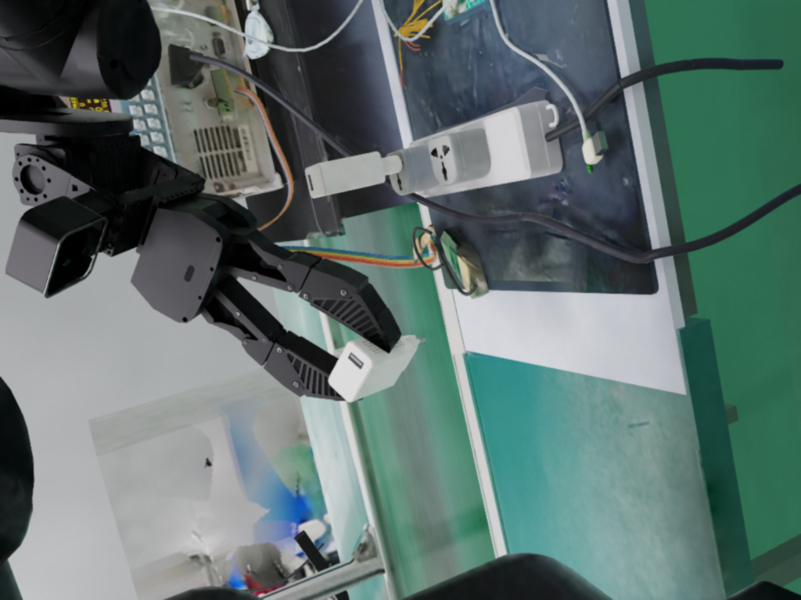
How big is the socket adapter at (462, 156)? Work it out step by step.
True size ≈ 4.5 cm
Edges: (431, 163), (488, 151)
Apparent size = √((488 − 431)² + (163 − 151)²) = 58 px
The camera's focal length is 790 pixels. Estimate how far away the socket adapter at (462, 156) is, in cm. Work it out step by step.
Distance = focal length × true size / apparent size = 790 × 4.5 / 58 = 61.3 cm
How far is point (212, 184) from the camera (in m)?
0.794
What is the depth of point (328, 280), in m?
0.532
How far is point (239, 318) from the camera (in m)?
0.560
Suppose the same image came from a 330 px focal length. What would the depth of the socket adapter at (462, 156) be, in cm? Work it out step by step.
Distance = focal length × true size / apparent size = 330 × 4.5 / 58 = 25.6 cm
